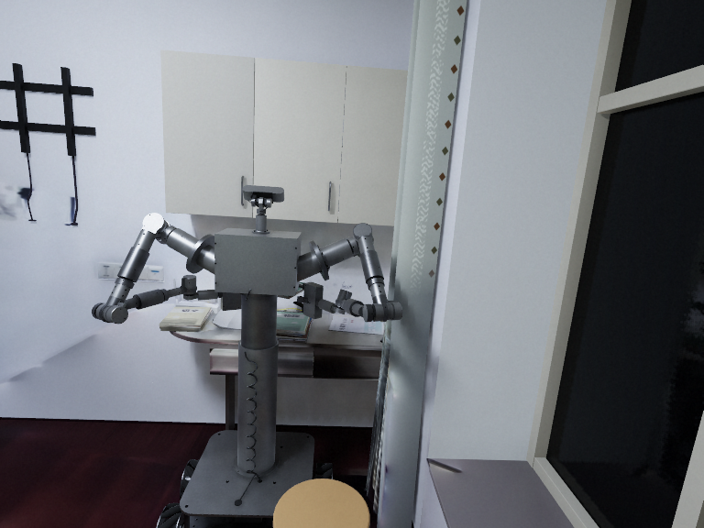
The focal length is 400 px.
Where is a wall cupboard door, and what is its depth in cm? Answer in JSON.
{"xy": [306, 122], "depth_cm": 178.7}
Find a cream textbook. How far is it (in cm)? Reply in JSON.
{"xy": [198, 316], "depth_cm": 198.2}
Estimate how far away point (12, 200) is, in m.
2.080
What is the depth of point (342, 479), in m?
2.028
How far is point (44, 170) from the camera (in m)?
2.059
